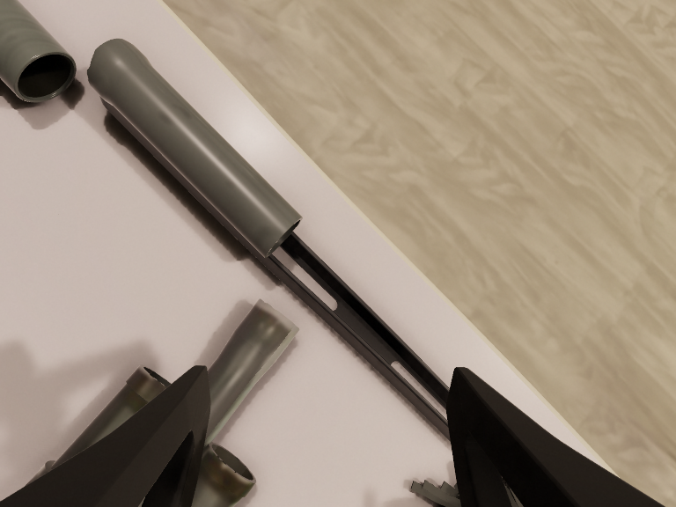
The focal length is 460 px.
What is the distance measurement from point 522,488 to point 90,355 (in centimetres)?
20.9

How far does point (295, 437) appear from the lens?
0.754 ft

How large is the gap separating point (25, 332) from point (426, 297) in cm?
19.9

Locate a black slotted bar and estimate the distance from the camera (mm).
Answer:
(389, 347), 242 mm

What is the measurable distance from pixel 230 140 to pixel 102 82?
0.07 metres

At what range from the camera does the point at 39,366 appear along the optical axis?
216 millimetres

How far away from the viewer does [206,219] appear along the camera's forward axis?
9.45 inches

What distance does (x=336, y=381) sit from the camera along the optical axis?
23.7 cm

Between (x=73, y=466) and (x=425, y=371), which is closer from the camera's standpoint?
(x=73, y=466)

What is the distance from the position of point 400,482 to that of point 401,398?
41 mm

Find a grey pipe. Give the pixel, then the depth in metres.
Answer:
[262,226], 0.207 metres

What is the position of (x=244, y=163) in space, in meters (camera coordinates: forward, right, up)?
(0.214, -0.044, 0.042)

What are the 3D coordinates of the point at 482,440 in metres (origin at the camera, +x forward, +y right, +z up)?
(0.090, 0.028, -0.036)

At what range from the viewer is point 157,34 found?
25.2 cm

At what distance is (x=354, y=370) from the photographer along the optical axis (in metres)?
0.24

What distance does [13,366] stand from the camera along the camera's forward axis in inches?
8.43

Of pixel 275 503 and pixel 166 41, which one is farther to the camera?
pixel 166 41

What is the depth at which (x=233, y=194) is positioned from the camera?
0.21m

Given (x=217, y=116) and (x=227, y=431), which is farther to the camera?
(x=217, y=116)
